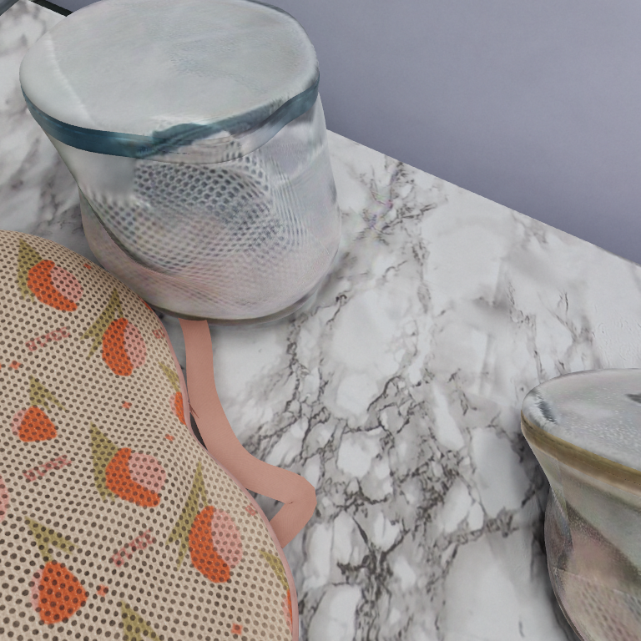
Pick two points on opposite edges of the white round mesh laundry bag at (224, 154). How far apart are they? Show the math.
True size ≈ 14.4 cm
Opposite edges: (74, 177), (327, 140)
Apparent size = √((327 − 74)² + (177 − 140)²) = 256 px
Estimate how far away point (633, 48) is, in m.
0.49
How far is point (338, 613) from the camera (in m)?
0.32
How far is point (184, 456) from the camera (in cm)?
29.9
